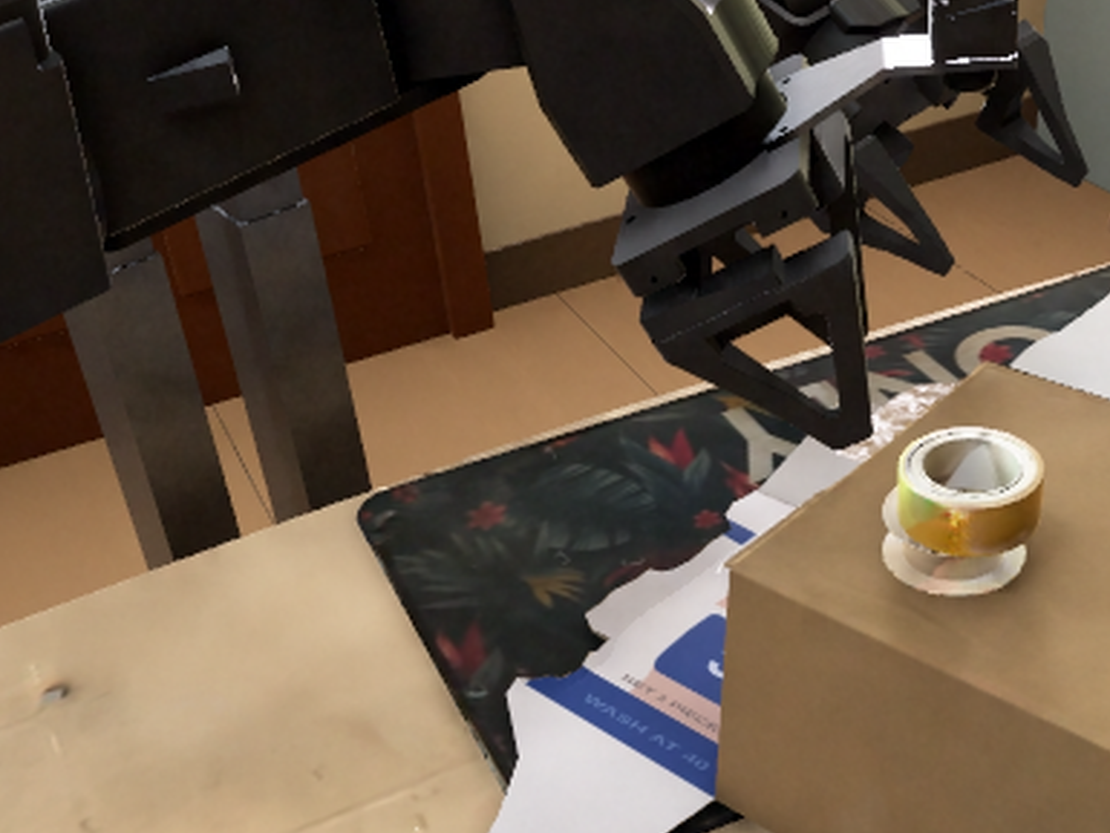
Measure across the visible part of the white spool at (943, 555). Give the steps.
Real size ~ 4.7 cm
Edge pixels: (891, 532), (1005, 583)
Size in pixels = sqrt((1005 - 891)**2 + (583 - 532)**2) = 125 px
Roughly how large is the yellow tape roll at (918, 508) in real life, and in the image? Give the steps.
Real size ~ 5.1 cm
Edge pixels: (897, 491), (1042, 491)
Size in pixels = 1042 - 897 = 145 px
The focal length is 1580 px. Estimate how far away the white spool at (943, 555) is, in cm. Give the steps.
Depth = focal length * real size / size in pixels = 1580 * 4.7 / 125 = 59.4 cm
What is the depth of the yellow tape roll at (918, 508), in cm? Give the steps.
Depth = focal length * real size / size in pixels = 1580 * 5.1 / 145 = 55.6 cm
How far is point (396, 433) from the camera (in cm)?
235.9
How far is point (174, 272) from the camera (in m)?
2.34
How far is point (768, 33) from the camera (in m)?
0.48
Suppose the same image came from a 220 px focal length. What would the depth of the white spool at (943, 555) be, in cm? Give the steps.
Depth = focal length * real size / size in pixels = 220 * 4.7 / 125 = 8.3 cm
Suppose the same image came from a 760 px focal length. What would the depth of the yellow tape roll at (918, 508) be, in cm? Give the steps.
Depth = focal length * real size / size in pixels = 760 * 5.1 / 145 = 26.7 cm
